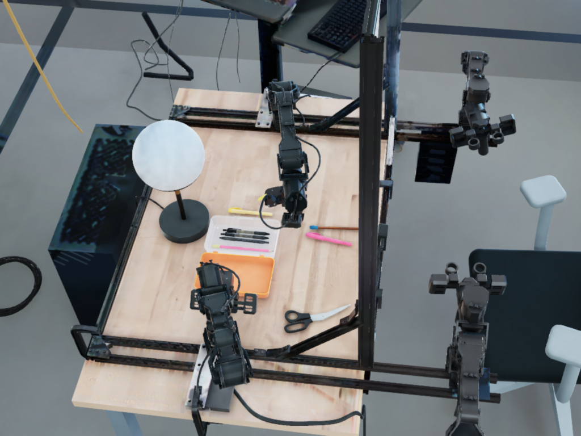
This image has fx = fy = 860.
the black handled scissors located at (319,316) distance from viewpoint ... 234 centimetres.
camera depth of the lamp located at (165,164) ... 226 centimetres.
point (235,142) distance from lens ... 280 centimetres.
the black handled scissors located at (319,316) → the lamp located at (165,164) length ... 58 centimetres.
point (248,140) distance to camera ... 280 centimetres.
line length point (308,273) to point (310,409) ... 42 centimetres.
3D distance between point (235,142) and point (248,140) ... 4 centimetres.
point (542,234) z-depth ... 288 centimetres.
